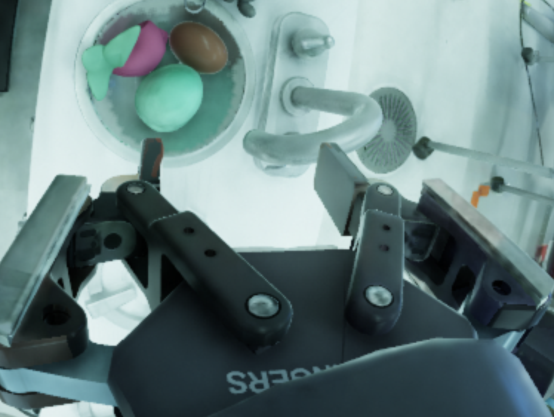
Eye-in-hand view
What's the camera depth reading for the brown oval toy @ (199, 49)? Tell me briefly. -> Looks like 33.9 centimetres.
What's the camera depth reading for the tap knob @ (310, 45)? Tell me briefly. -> Looks like 32.3 centimetres.
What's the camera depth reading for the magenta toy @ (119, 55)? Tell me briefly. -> Looks like 30.1 centimetres.
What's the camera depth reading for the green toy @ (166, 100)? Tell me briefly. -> Looks like 33.0 centimetres.
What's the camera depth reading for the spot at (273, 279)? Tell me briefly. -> Looks like 9.4 centimetres.
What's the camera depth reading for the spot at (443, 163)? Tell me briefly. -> Looks like 118.4 centimetres.
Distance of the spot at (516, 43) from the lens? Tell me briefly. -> The depth is 124.7 centimetres.
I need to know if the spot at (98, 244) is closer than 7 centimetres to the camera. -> nope
